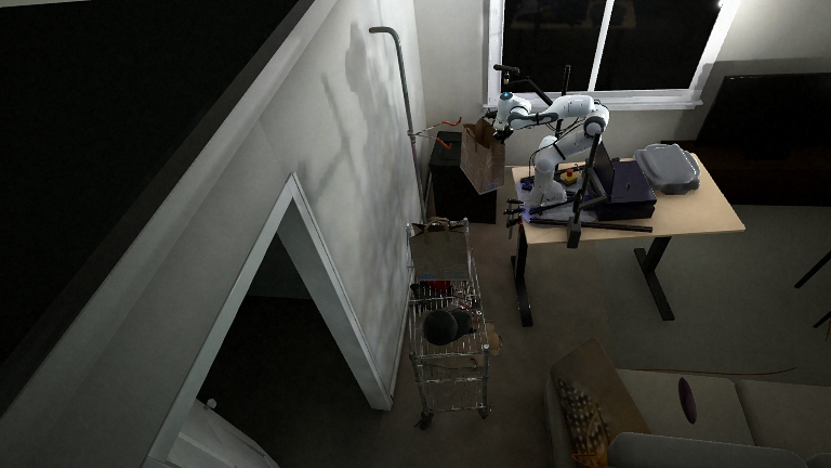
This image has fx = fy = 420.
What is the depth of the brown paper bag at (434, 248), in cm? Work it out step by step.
Physical size ~ 31.1 cm
Endpoints: (411, 248), (469, 248)
Size in pixels = 469 - 411 = 58 px
Distance from the camera = focal length * physical size / size in pixels = 420 * 31.1 / 58 = 225.2 cm
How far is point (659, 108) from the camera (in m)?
3.662
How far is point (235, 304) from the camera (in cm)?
113.0
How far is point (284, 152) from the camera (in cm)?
137.6
